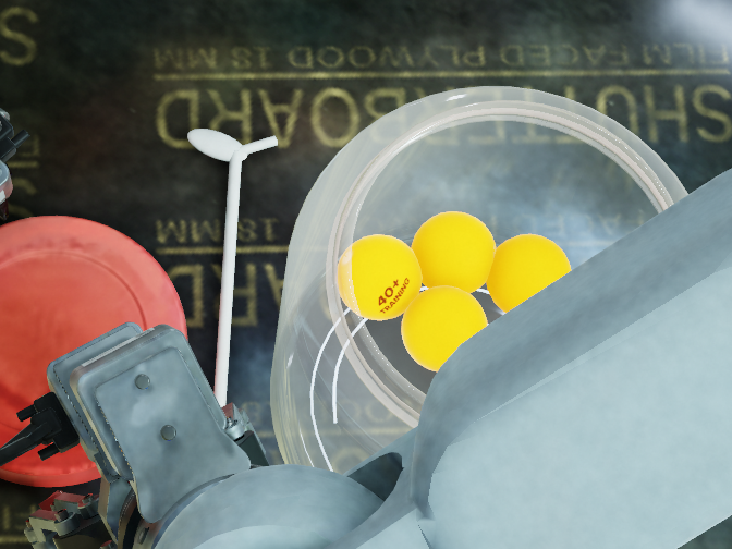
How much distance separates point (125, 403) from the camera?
0.704 meters

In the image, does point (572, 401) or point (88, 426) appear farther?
point (88, 426)

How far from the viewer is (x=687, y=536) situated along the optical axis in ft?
1.969

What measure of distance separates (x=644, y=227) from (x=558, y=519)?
0.348 feet

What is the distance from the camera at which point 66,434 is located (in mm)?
809

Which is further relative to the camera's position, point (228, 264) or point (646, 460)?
point (228, 264)

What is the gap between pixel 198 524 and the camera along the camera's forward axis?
0.642 meters

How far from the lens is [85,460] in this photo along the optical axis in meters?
0.945

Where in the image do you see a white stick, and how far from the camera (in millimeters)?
[206, 139], 1017 millimeters

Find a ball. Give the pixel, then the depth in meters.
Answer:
(460,255), 0.972 meters

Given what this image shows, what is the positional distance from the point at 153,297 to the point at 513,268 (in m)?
0.172

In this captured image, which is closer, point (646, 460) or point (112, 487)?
point (646, 460)

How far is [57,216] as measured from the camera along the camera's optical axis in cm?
98.3

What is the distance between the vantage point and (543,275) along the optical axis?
0.972m

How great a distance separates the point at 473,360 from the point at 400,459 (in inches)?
2.14

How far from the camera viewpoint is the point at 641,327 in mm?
585

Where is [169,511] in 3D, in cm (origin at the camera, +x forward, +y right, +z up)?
(70.9, -6.8, -8.2)

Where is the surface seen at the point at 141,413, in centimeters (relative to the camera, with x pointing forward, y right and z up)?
(70.6, -7.7, -4.8)
